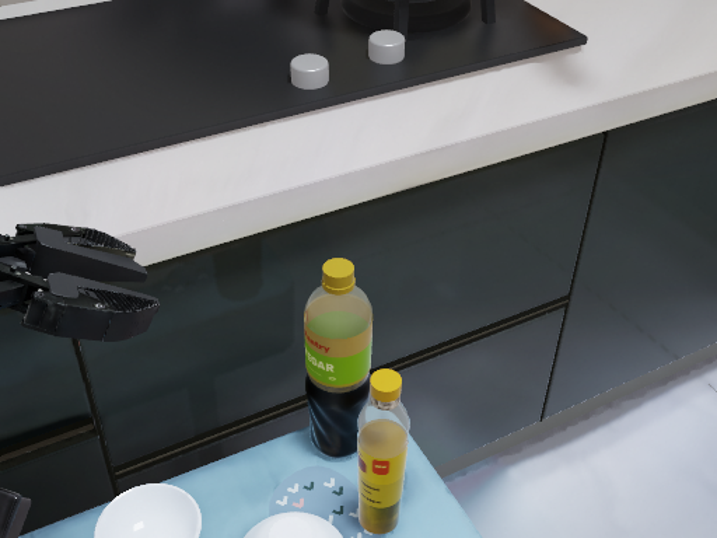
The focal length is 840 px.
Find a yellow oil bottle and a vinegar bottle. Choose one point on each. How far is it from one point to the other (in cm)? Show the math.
Yellow oil bottle: pixel (384, 449), depth: about 74.9 cm
Vinegar bottle: pixel (346, 376), depth: about 82.3 cm
Offset in the image plane: about 6.5 cm
Depth offset = 82.3 - 74.9 = 7.4 cm
Total distance = sqrt(offset in the image plane^2 + depth offset^2) = sqrt(6.5^2 + 7.4^2) = 9.8 cm
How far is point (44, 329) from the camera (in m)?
0.559
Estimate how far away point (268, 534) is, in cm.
79.2
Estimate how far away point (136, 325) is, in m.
0.594
